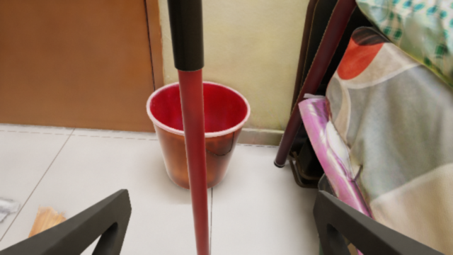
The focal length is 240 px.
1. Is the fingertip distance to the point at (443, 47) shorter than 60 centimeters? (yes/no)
Yes
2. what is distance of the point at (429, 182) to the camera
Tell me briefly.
Roughly 35.6 centimeters.
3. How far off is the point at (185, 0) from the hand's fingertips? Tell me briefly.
roughly 11.8 centimeters
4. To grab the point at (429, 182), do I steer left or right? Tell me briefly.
Right, as far as I can tell.
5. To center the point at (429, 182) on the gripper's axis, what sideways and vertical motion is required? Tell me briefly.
It's 30.8 centimeters to the right and 14.7 centimeters down.
